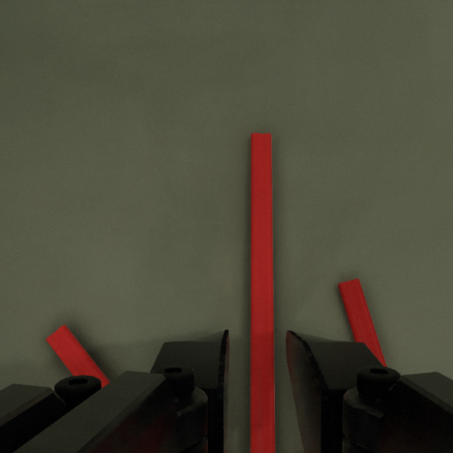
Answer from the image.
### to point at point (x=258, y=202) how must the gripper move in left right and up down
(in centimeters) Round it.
right 0cm, then up 4cm

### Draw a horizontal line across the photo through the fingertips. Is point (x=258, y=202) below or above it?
above

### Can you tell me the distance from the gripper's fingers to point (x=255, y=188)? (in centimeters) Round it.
5cm

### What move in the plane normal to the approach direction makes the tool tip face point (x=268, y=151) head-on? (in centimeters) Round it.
right 0cm, then up 5cm

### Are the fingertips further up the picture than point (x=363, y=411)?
yes

